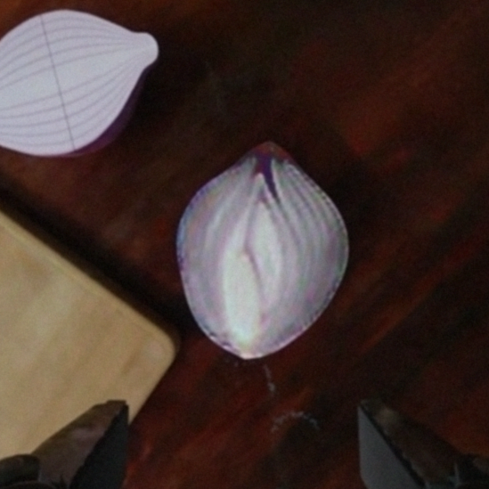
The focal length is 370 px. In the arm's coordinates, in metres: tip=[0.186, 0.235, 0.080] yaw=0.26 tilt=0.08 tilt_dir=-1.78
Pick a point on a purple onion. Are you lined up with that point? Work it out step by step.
Purple onion: pixel (262, 240)
Spot straight below the gripper: (245, 345)
Gap right in the picture ≈ 0.008 m
Gap up in the picture ≈ 0.048 m
Picture right, in the arm's axes = (cos(yaw), sin(yaw)) = (cos(0.26), sin(0.26)) = (0.966, 0.257)
Picture up, in the arm's axes = (-sin(yaw), cos(yaw)) = (-0.257, 0.966)
Move = gap right * picture right + gap up * picture up = 0.008 * (0.966, 0.257) + 0.048 * (-0.257, 0.966) = (-0.005, 0.048) m
Goal = tip + move = (0.186, 0.235) + (-0.005, 0.048) = (0.181, 0.283) m
Length of the move = sqrt((-0.005)^2 + 0.048^2) = 0.048 m
Lined up (within 0.02 m)? 0.048 >= 0.02, so no
